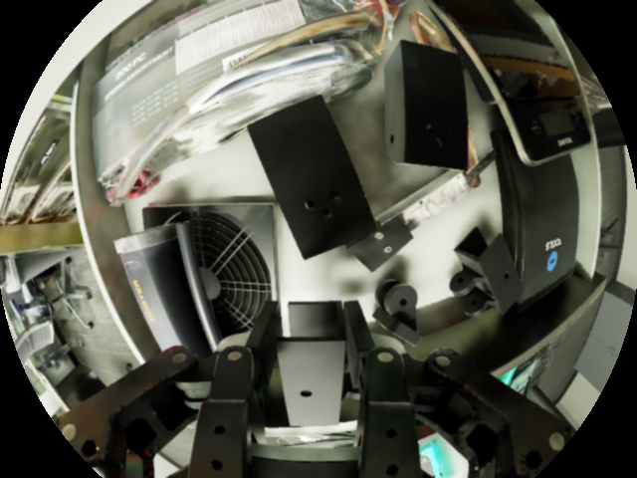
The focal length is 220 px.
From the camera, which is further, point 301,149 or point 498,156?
point 498,156

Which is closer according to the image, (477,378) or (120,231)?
(477,378)

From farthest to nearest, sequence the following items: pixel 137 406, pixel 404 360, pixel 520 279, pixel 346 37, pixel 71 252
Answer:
pixel 71 252, pixel 520 279, pixel 346 37, pixel 404 360, pixel 137 406

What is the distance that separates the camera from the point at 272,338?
0.276ft

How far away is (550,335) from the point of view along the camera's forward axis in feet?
0.363

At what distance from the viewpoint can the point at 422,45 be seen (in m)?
0.088

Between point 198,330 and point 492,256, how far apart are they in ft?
0.748

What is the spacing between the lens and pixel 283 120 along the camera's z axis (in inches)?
4.12

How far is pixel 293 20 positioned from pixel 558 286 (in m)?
0.376

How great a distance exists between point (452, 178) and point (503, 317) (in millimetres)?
156

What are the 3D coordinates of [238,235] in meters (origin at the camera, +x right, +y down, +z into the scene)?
(-0.058, -0.003, 0.153)

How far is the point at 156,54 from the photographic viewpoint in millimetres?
98

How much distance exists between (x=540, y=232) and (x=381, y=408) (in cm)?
21.3

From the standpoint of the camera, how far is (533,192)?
0.124m

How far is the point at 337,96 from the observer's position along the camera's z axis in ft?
0.444

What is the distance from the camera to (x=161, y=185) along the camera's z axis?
0.154 meters

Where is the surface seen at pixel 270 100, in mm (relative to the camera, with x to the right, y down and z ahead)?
(-31, -88, 119)

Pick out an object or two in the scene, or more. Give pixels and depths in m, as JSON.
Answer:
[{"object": "black kitchen scale", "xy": [528, 100], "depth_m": 0.097}, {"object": "metal bar", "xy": [405, 214], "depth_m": 0.148}, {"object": "plastic bag", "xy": [188, 128], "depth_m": 0.111}, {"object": "dark cylinder", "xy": [161, 266], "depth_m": 0.120}]
